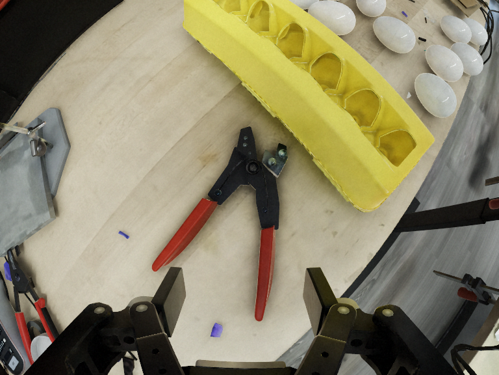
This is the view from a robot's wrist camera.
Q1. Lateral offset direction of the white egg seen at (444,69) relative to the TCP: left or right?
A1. The white egg seen at (444,69) is positioned to the gripper's right.

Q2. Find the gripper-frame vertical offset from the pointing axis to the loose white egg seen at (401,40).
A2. In the end effector's frame, the vertical correction needed to align with the loose white egg seen at (401,40) is 0.217m up.

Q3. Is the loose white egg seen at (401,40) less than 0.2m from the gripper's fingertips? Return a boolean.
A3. false

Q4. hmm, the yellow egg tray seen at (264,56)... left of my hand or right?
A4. With the gripper as reference, the yellow egg tray seen at (264,56) sits to the right.

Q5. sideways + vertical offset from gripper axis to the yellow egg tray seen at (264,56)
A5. The alignment correction needed for the yellow egg tray seen at (264,56) in the tool frame is 0.015m right and 0.151m up.

